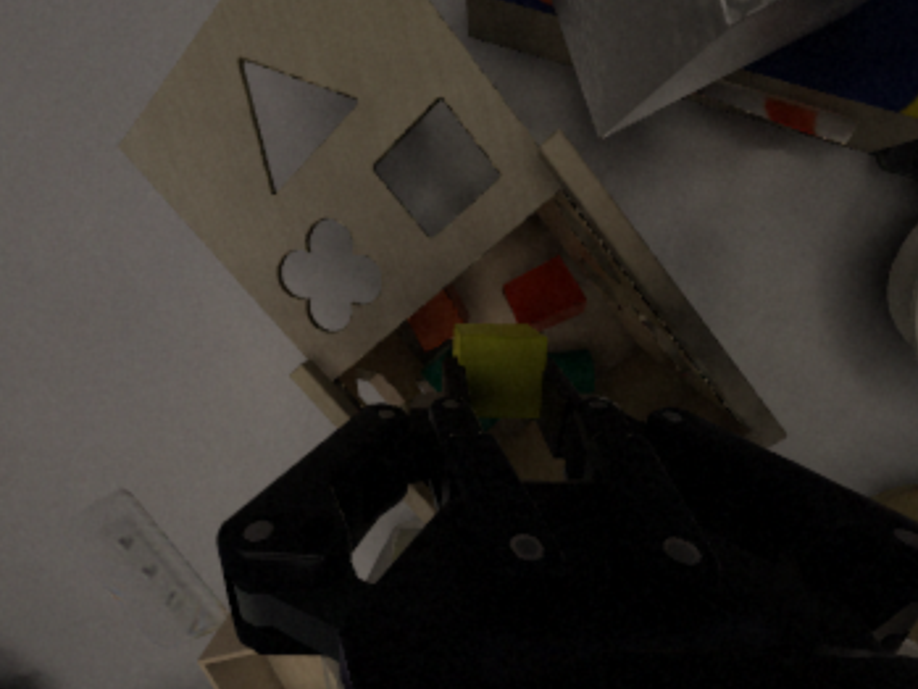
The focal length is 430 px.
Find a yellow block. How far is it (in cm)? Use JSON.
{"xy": [508, 377], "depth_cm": 15.4}
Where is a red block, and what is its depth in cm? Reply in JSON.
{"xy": [540, 285], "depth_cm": 25.3}
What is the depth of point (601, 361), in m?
0.289
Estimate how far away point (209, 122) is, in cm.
17.1
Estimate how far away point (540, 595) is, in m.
0.066
